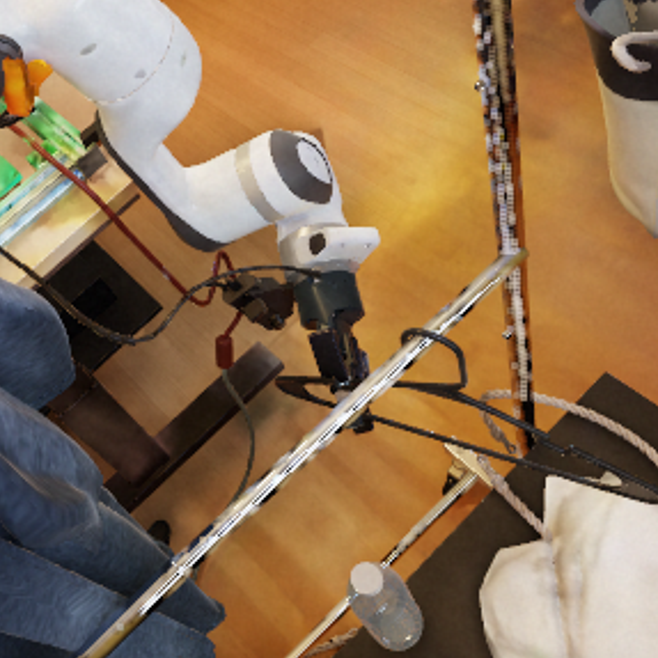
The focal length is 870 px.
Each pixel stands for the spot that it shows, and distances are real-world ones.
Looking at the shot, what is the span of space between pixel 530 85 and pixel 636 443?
3.699 ft

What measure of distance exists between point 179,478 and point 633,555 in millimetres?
925

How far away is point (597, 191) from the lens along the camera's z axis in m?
1.823

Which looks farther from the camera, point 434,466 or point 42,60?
point 434,466

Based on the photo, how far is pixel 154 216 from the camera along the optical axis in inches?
80.60

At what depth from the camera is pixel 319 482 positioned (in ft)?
5.385

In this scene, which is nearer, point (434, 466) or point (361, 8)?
point (434, 466)

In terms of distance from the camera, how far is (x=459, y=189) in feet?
6.223

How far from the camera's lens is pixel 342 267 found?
100.4 centimetres

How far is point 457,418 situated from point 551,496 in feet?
1.868

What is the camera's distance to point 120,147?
0.829 m

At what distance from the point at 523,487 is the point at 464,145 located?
3.400 ft

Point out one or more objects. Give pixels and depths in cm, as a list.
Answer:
- white cloth (624,599): 97.7 cm
- water bottle (367,585): 87.8 cm
- black hanger (654,494): 86.5 cm

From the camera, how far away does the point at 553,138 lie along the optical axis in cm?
190.9

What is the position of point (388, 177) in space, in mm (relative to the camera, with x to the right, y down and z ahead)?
(127, -338, 1953)

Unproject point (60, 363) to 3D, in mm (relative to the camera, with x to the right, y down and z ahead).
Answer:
(-221, 29, 697)

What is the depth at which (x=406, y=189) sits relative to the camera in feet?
6.320

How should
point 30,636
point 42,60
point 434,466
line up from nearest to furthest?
point 30,636
point 42,60
point 434,466
